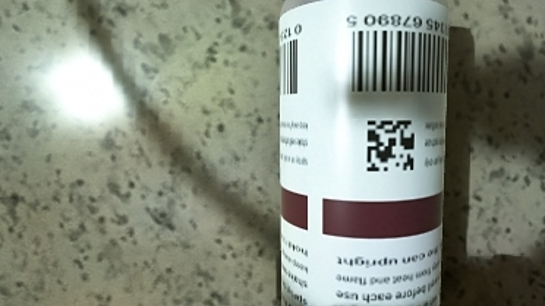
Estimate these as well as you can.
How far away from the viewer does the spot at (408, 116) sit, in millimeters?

roughly 91 mm

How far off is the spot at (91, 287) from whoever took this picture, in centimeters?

roughly 16.0 cm

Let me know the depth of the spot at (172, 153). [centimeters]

roughly 15.1 cm

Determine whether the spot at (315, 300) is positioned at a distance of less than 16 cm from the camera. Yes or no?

yes

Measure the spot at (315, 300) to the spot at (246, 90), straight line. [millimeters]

roughly 83 mm

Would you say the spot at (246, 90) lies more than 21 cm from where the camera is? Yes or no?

no

